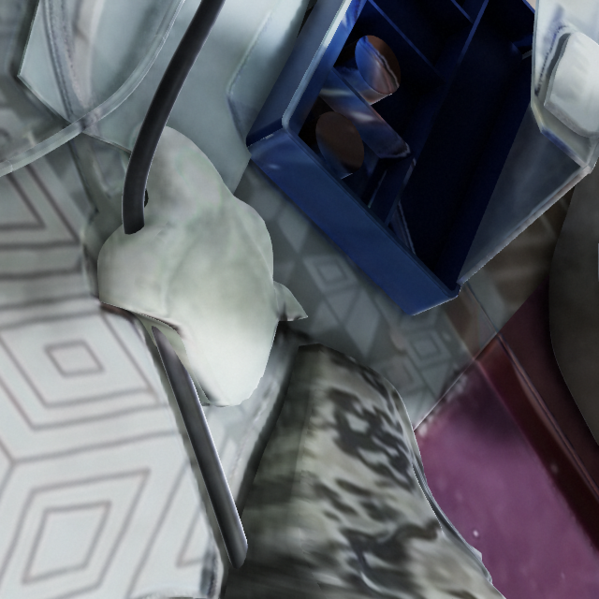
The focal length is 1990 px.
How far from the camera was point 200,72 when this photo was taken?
0.562 meters

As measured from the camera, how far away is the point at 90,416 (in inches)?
19.72

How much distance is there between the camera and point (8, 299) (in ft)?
1.623

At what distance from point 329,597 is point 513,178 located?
0.163 metres

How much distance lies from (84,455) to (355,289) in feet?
0.390

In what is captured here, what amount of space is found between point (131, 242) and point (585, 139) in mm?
129

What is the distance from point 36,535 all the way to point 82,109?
118 millimetres

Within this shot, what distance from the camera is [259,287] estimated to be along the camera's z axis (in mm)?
532

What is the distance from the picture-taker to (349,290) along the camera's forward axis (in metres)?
0.581

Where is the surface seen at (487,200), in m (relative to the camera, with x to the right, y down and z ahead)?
(0.057, -0.030, 0.610)

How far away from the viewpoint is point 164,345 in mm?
517

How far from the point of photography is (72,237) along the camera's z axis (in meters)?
0.515

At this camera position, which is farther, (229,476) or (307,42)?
(307,42)

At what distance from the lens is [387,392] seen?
56.2cm

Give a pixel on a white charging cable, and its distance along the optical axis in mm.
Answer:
(162, 36), 548 mm

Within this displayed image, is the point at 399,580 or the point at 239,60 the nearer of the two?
the point at 399,580

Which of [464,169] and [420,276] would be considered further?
[464,169]

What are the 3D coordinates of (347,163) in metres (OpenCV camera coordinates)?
(0.014, -0.039, 0.569)
